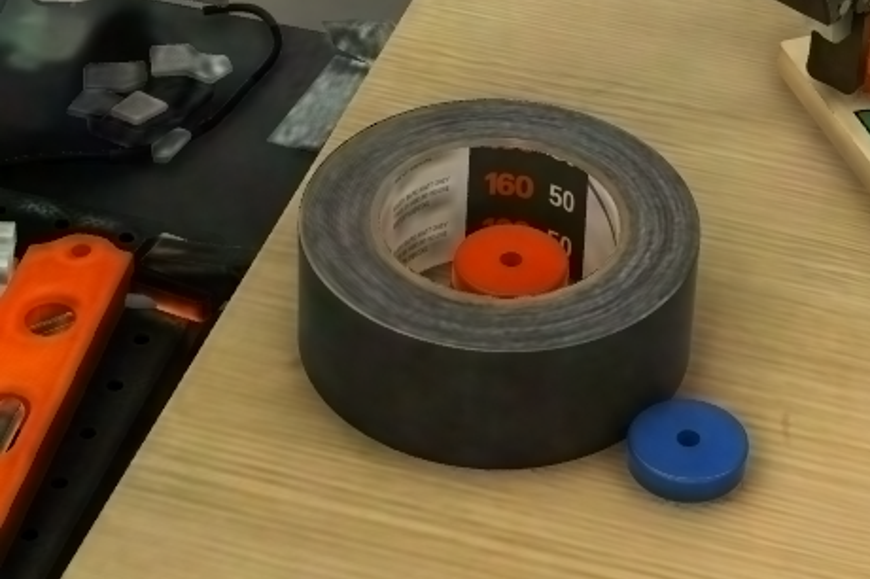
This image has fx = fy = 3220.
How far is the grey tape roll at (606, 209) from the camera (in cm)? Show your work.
Actual span ≈ 12.3 cm
Opposite edges: (298, 283), (695, 283)
Apparent span = 695 - 298 = 397 px
Depth = focal length × actual span / apparent span = 3220 × 12.3 / 397 = 99.8 cm
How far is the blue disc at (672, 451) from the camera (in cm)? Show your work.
Actual span ≈ 3.7 cm
Opposite edges: (626, 451), (748, 451)
Apparent span = 748 - 626 = 122 px
Depth = focal length × actual span / apparent span = 3220 × 3.7 / 122 = 97.7 cm
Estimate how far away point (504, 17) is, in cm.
118.8
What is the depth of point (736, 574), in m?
0.960
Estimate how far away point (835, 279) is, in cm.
107.5
